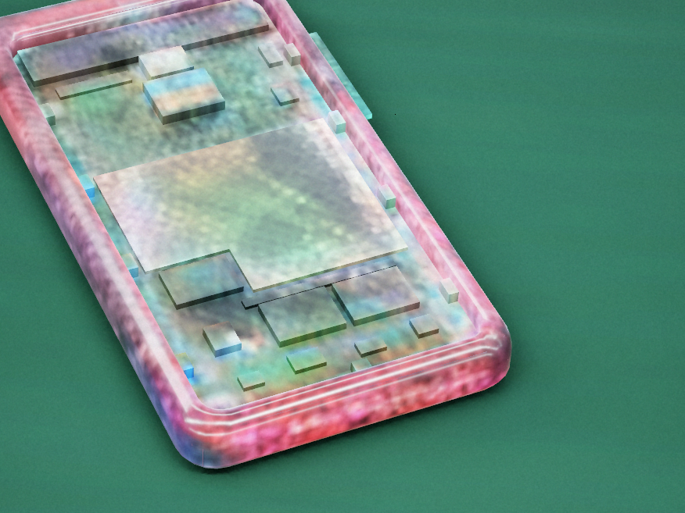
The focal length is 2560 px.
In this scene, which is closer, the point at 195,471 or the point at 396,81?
the point at 195,471

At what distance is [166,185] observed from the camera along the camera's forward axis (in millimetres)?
482

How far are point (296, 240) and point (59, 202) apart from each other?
4.5 cm

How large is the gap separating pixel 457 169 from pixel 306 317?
6.1 centimetres

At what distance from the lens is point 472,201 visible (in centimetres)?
49.7

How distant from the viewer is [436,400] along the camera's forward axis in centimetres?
45.3

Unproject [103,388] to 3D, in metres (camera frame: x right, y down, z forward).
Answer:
(-0.043, 0.024, 0.456)

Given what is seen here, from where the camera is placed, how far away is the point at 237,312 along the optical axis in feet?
1.51

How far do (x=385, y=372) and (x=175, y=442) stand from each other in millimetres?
38

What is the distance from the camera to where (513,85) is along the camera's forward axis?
1.714ft

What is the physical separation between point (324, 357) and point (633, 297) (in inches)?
2.54

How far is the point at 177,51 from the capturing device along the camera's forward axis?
508mm

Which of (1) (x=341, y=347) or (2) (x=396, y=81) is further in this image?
(2) (x=396, y=81)

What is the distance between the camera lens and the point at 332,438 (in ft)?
1.48

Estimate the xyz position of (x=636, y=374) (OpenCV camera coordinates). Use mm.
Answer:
(53, 21, 465)

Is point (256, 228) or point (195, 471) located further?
point (256, 228)

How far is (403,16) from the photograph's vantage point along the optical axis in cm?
53.7
